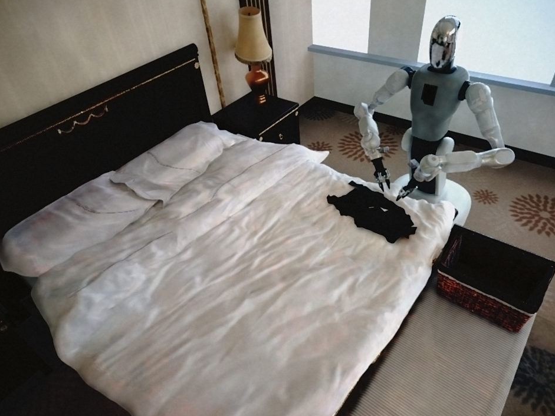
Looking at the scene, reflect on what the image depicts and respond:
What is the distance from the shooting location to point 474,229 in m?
2.867

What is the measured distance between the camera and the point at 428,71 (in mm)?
2075

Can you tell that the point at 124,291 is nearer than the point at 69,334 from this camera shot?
No

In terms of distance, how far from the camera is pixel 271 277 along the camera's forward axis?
1916mm

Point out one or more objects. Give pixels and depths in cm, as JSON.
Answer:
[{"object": "rectangular basket", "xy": [498, 271], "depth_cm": 196.9}, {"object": "bedside lamp", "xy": [256, 45], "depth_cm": 294.3}, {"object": "white duvet", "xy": [291, 314], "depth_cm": 175.4}, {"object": "white pillow", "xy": [112, 211], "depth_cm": 235.9}]

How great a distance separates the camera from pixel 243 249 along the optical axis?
2.095 meters

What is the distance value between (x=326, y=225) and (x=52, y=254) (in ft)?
4.971

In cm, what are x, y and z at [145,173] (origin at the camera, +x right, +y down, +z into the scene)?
(-89.5, -23.5, 264.7)

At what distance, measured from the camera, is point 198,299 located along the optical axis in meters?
1.877

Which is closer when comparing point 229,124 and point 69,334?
point 69,334

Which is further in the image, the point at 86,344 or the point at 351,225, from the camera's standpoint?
the point at 351,225

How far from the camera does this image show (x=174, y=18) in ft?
9.000

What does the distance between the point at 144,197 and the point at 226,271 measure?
813mm

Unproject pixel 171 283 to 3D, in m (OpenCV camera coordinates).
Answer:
(-0.538, 0.387, 1.980)

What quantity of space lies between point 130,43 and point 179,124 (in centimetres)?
67.4

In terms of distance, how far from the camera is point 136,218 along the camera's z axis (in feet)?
7.658

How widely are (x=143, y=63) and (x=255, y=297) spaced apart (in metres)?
1.839

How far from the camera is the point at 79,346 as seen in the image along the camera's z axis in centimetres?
176.8
